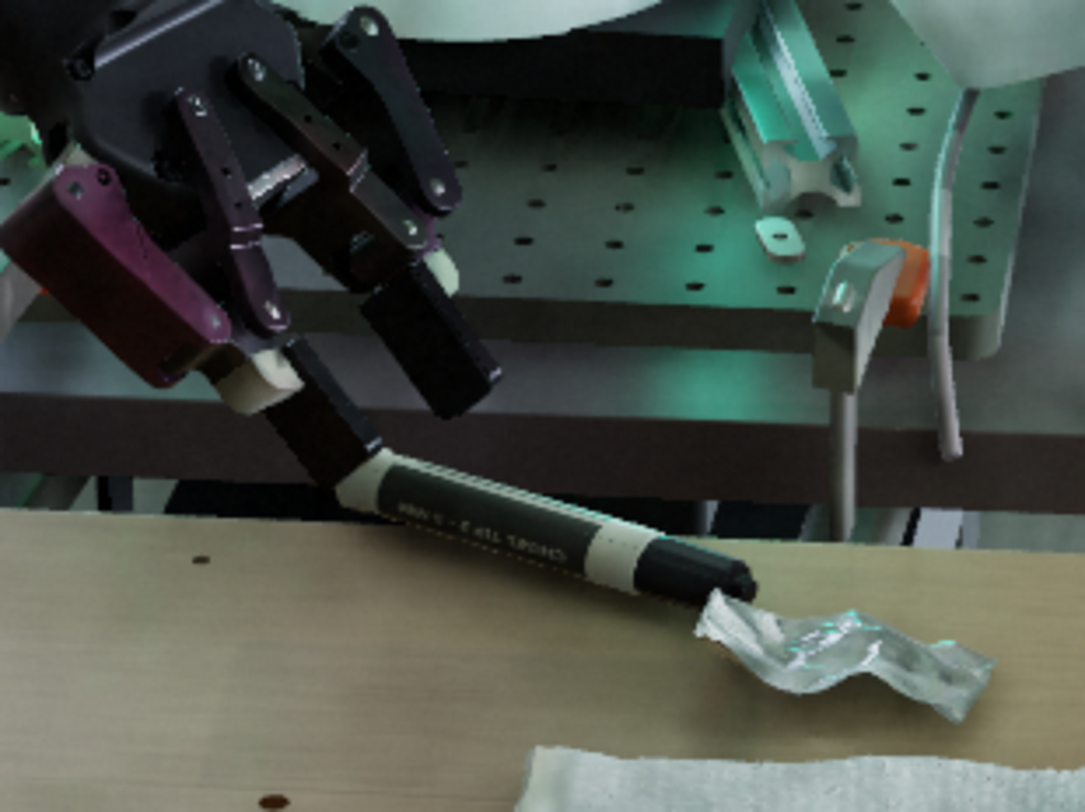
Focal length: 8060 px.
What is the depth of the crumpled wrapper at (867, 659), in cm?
199.5
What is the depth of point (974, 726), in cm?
196.5
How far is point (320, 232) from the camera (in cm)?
207.0
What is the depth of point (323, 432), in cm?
202.8
